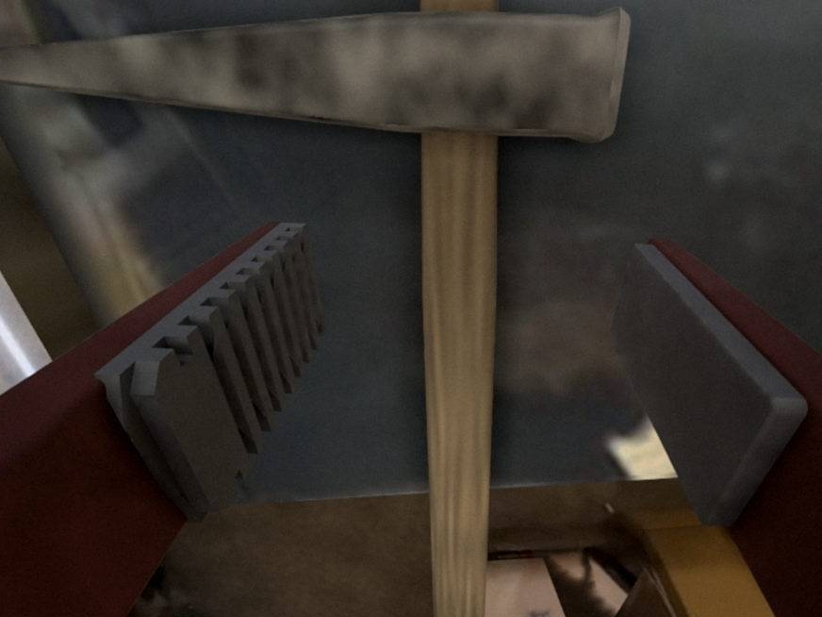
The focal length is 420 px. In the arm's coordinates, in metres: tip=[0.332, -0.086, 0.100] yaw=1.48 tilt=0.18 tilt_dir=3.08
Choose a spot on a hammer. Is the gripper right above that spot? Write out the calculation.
Hammer: pixel (312, 68)
Spot straight below the gripper: (471, 235)
Offset right in the image ~ -0.041 m
Offset up in the image ~ 0.039 m
Image right, in the arm's axes = (cos(yaw), sin(yaw)) = (cos(1.48), sin(1.48)) = (0.091, 0.996)
Image up, in the arm's axes = (-sin(yaw), cos(yaw)) = (-0.996, 0.091)
Move = offset right * image right + offset up * image up = -0.041 * (0.091, 0.996) + 0.039 * (-0.996, 0.091) = (-0.043, -0.037) m
Goal = tip + move = (0.332, -0.086) + (-0.043, -0.037) = (0.289, -0.123) m
Length of the move = sqrt((-0.043)**2 + (-0.037)**2) = 0.057 m
Lined up (within 0.02 m)? 0.057 >= 0.02, so no
